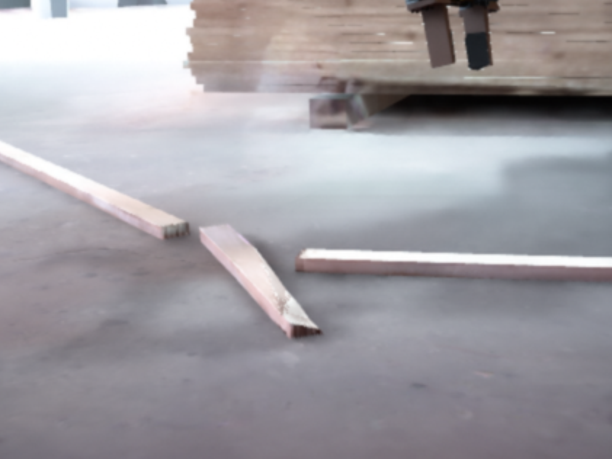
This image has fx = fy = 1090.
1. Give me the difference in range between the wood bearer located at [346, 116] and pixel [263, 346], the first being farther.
By about 1.24 m.
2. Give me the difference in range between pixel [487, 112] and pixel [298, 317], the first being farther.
By about 1.34 m.
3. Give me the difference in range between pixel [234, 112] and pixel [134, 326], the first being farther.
By about 1.49 m.
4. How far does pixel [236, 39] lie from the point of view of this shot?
2.40 m.
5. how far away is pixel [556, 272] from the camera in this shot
Approximately 1.19 m.
